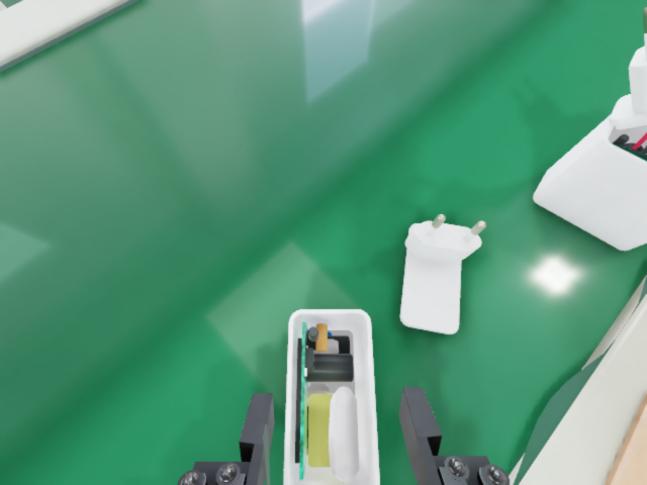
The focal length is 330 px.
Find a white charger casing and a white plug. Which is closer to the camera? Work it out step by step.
White charger casing: at (338, 443), depth ≈ 10.7 cm
White plug: at (424, 262), depth ≈ 17.9 cm
Depths: 10.7 < 17.9
Answer: white charger casing
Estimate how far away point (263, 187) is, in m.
0.203
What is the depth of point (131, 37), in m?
0.251
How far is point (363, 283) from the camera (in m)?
0.181
